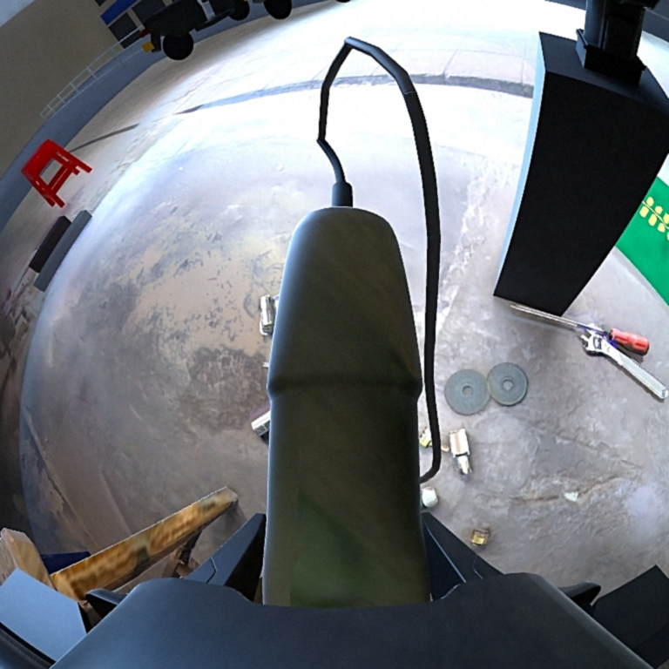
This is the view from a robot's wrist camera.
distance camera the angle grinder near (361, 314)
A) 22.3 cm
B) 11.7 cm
B)
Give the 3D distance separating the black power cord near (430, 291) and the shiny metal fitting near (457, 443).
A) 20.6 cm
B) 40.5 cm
B)
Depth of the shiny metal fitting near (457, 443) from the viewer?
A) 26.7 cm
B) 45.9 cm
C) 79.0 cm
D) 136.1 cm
B)
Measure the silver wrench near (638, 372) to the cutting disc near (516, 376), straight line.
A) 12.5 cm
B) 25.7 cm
B)
